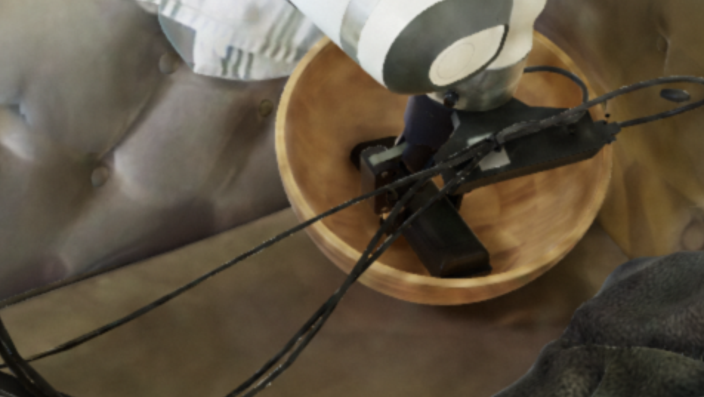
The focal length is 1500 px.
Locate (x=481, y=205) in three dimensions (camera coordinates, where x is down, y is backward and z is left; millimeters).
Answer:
(6, -1331, -115)

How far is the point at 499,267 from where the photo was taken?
127.8 cm

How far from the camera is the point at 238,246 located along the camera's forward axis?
1.343 metres

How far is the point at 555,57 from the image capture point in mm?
1278

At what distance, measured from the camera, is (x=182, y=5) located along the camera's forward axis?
121.2 centimetres

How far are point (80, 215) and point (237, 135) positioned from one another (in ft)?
0.497

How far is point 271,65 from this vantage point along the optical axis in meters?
1.278

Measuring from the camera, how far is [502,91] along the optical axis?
1137 mm

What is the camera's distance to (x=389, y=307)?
50.14 inches

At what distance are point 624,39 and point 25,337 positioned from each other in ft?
1.846

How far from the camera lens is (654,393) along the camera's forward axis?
3.340 ft

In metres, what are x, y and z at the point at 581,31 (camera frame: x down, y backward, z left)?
(-0.148, -1.326, -0.205)

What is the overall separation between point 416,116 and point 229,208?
24.6 cm

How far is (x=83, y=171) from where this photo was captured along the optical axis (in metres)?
1.271

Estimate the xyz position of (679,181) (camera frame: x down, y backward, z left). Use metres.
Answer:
(-0.015, -1.267, -0.279)
